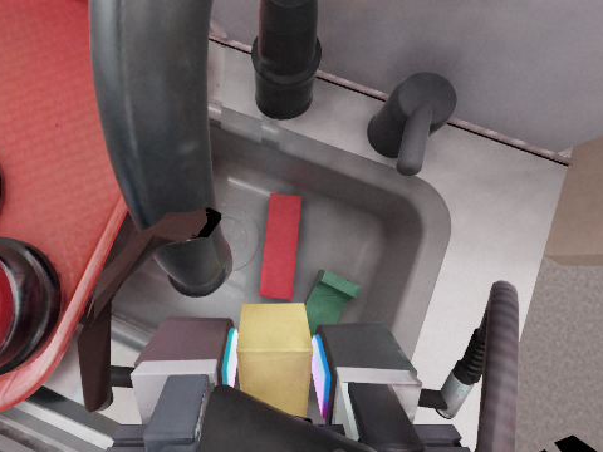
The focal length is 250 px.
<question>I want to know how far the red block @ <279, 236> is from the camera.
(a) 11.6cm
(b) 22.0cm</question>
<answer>b</answer>
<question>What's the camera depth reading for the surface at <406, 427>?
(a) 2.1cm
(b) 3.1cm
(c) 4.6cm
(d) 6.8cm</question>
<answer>d</answer>
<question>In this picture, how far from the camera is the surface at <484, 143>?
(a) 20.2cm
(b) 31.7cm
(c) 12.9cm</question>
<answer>a</answer>
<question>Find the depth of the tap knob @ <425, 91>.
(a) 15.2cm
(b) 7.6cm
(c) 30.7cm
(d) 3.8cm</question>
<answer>a</answer>
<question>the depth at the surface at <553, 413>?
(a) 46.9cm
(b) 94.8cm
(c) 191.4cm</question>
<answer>b</answer>
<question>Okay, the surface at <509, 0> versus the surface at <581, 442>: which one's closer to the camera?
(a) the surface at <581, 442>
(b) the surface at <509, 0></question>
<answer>a</answer>
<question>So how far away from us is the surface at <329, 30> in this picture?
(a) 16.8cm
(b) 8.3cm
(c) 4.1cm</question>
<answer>a</answer>
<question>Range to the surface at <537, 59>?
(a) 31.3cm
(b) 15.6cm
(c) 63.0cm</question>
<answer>b</answer>
